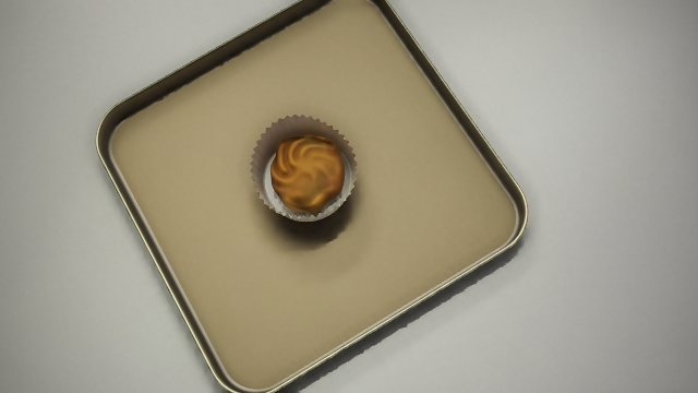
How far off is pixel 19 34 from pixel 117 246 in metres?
0.155

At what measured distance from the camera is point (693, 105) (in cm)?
42.7

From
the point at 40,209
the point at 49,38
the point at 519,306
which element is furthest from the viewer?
the point at 49,38

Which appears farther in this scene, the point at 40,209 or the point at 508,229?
the point at 40,209

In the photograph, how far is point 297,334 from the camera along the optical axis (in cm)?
40.7

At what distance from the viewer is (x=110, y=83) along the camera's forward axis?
18.12 inches

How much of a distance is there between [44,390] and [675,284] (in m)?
0.338

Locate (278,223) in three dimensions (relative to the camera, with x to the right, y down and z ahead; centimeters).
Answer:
(-3.9, 1.5, 42.5)

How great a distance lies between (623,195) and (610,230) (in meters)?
0.021

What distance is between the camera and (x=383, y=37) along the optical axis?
45.3 centimetres

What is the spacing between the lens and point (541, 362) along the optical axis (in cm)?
39.3

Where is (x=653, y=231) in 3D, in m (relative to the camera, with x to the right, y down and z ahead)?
(0.162, 0.019, 0.408)

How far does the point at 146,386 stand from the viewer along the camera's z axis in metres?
0.406

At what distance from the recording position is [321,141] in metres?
0.425

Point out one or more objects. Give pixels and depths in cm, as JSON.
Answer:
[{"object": "brown swirl cookie", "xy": [315, 163], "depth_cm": 41.6}, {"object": "paper baking cup", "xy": [313, 128], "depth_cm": 42.5}]

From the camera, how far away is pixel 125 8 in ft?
1.557

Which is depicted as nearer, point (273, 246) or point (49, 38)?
point (273, 246)

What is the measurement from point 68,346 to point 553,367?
258 millimetres
